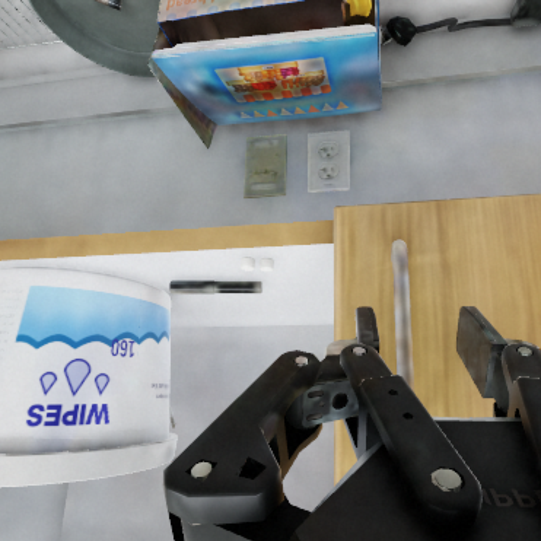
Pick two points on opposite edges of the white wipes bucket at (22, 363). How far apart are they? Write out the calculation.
Real size ≈ 13.9 cm
Edges: (45, 267), (45, 451)
Size in pixels = 451 − 267 = 184 px
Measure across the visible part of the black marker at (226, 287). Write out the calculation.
Real size ≈ 8.1 cm
Edges: (169, 287), (262, 287)
Size in pixels = 262 − 169 = 93 px
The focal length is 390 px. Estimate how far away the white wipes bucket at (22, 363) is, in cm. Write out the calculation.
Distance = focal length × real size ÷ size in pixels = 390 × 13.9 ÷ 184 = 29.5 cm
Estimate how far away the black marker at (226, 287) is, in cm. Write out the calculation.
Distance = focal length × real size ÷ size in pixels = 390 × 8.1 ÷ 93 = 34.0 cm
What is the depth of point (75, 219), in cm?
70.7
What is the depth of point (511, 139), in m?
0.616
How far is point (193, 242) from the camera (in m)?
0.281
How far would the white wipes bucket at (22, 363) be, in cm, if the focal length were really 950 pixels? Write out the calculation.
Distance = focal length × real size ÷ size in pixels = 950 × 13.9 ÷ 184 = 71.8 cm
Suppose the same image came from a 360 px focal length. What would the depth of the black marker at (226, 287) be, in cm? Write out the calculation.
Distance = focal length × real size ÷ size in pixels = 360 × 8.1 ÷ 93 = 31.4 cm
